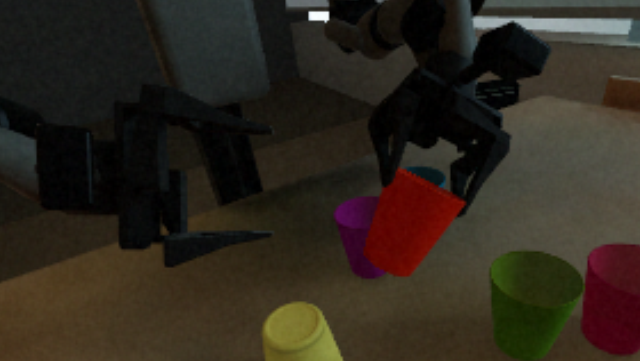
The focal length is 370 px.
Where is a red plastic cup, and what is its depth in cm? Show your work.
Pixel: (405, 236)
Opposite edges: (379, 203), (434, 244)
Size in the image = √((434 − 379)² + (244 − 203)²) = 69 px
Physical size ≈ 6.1 cm
Distance from the camera = focal length × physical size / size in the image = 370 × 6.1 / 69 = 32.7 cm
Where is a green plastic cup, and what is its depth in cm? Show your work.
Pixel: (542, 282)
Opposite edges: (537, 251), (537, 358)
Size in the image = 358 − 251 = 107 px
Physical size ≈ 10.1 cm
Distance from the camera = focal length × physical size / size in the image = 370 × 10.1 / 107 = 34.9 cm
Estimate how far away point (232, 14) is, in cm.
61.1
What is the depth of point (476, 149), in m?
0.37
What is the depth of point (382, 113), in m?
0.35
